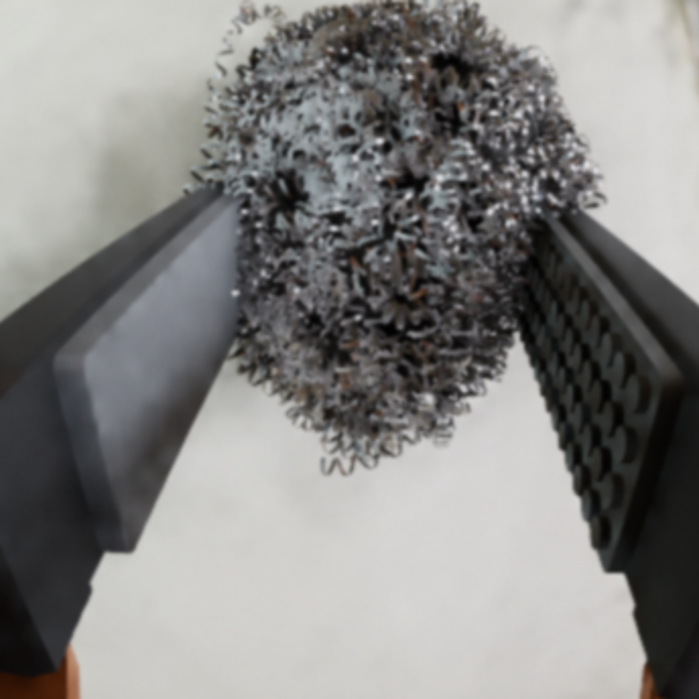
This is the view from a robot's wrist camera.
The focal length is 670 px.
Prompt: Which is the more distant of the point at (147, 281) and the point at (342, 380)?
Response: the point at (342, 380)

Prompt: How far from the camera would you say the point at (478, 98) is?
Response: 8.4 cm

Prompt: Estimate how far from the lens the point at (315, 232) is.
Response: 9.1 cm

